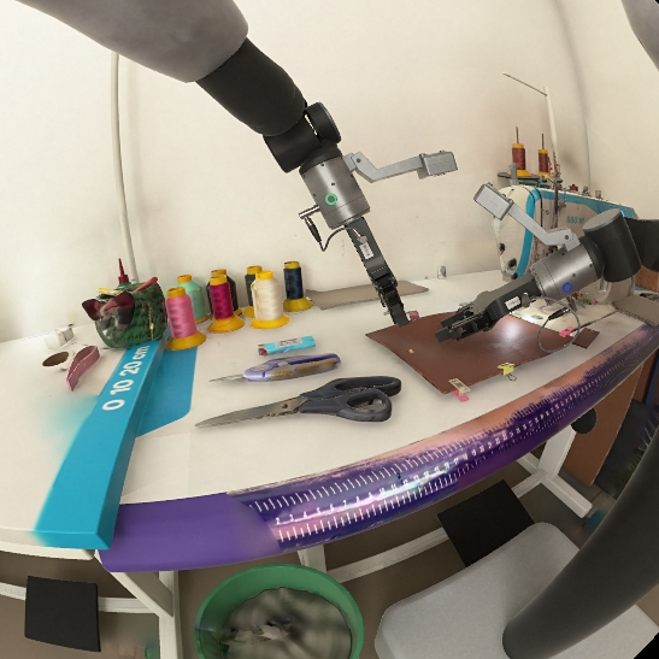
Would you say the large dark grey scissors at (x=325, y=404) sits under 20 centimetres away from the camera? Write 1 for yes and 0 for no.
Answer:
0
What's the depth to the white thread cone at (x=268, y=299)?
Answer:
About 52.3 centimetres.
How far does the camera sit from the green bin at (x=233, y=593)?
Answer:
Somewhere near 41.9 centimetres.
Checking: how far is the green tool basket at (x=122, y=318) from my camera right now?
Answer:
40.0 centimetres.
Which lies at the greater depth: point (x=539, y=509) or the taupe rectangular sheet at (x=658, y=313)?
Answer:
Point (x=539, y=509) is farther.
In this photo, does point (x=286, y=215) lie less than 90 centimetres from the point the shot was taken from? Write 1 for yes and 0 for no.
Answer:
1
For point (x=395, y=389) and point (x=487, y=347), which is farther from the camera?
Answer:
Point (x=487, y=347) is further.
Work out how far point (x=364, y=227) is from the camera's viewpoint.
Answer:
About 36.2 centimetres.
